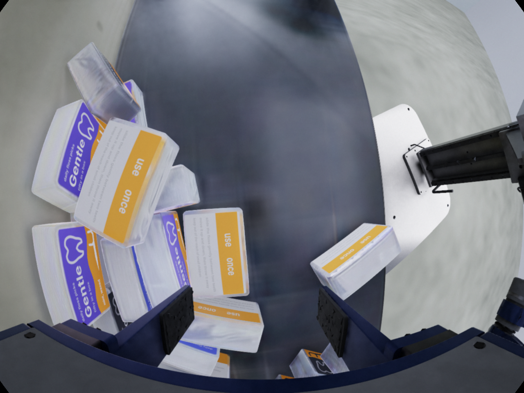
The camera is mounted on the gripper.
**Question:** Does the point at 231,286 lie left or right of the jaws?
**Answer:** Left.

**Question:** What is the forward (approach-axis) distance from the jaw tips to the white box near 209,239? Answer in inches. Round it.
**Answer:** Looks like 2 inches.

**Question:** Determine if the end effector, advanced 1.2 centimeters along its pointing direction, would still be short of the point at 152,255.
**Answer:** Yes

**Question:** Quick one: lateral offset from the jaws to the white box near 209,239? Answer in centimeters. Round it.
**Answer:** That's 4 centimeters to the left.

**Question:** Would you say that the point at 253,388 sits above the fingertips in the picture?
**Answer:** No.

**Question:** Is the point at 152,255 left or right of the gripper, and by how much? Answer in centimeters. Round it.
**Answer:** Just about 9 centimeters to the left.

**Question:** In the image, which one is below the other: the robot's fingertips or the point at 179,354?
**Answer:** In the image, the point at 179,354 is below the robot's fingertips.

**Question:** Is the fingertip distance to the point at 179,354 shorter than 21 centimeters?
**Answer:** Yes

